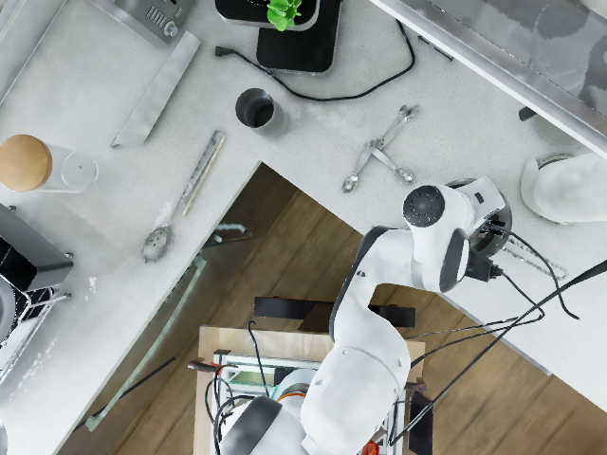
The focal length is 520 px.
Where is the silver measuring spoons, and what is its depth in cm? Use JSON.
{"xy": [349, 185], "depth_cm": 117.7}
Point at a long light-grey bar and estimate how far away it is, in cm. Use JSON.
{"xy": [151, 100], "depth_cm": 120.1}
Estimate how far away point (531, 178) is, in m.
1.090
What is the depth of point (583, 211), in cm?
89.5
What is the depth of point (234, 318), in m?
2.171
